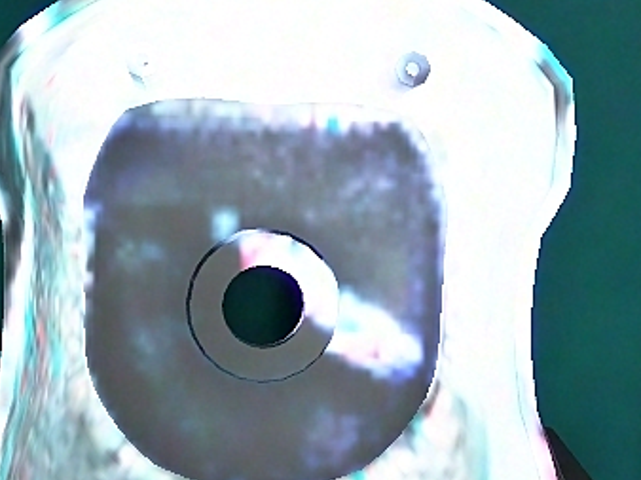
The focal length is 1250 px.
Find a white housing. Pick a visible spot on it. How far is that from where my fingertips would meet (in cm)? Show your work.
Where the fingertips would meet: at (271, 424), depth ≈ 15.8 cm
White housing: at (346, 154), depth ≈ 17.6 cm
Ahead = object depth − fingertip depth = 17.6 − 15.8 = 1.8 cm
Right of the fingertips ≈ 1.1 cm
Down from the fingertips ≈ -3.5 cm
Distance = √(ahead² + right² + down²) = √(1.8² + 1.1² + (-3.5)²) = 4.1 cm
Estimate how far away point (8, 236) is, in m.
0.15
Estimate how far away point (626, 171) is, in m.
0.20
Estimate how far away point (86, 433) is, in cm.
16.9
